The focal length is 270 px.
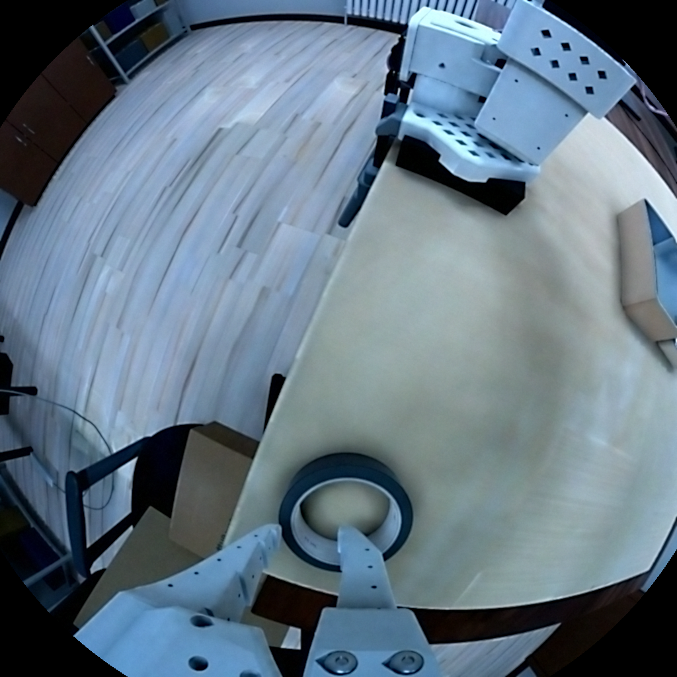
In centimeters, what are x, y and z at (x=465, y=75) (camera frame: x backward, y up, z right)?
(-8.1, 13.1, 6.3)

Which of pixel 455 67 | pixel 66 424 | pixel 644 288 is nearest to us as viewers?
pixel 455 67

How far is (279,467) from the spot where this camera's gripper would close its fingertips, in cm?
4.2

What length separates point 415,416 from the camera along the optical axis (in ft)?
0.425

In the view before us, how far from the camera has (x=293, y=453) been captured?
12.7 cm

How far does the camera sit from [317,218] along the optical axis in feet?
3.124

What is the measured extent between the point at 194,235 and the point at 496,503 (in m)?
1.182

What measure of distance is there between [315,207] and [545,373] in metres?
0.996

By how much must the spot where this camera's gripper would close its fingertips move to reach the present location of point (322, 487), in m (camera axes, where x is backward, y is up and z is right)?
(-0.032, 0.003, 0.000)

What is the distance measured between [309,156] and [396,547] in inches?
49.22

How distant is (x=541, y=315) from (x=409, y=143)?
0.127 m

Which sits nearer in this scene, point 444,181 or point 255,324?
point 444,181

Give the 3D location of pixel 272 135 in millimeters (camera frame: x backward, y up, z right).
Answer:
(-1001, 933, -303)

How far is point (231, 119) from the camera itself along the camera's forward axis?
1020mm

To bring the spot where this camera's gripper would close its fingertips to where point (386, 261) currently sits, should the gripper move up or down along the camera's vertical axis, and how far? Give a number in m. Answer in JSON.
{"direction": "up", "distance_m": 0.119}

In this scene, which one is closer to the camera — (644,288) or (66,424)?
(644,288)

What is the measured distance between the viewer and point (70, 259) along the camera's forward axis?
94.9cm

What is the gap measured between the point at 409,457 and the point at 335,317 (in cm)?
8.0

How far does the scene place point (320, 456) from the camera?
0.127m

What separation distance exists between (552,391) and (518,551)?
0.114 m

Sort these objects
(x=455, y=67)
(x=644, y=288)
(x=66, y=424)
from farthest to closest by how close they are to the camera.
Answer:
(x=66, y=424) > (x=644, y=288) > (x=455, y=67)

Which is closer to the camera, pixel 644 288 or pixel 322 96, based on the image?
pixel 644 288

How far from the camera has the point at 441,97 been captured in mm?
102

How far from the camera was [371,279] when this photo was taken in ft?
0.447

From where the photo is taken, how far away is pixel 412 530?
4.83 inches

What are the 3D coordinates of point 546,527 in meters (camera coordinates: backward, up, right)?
(-0.120, -0.133, 0.146)

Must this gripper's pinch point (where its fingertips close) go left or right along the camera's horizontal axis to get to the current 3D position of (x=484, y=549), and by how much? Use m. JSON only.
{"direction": "right", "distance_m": 0.100}
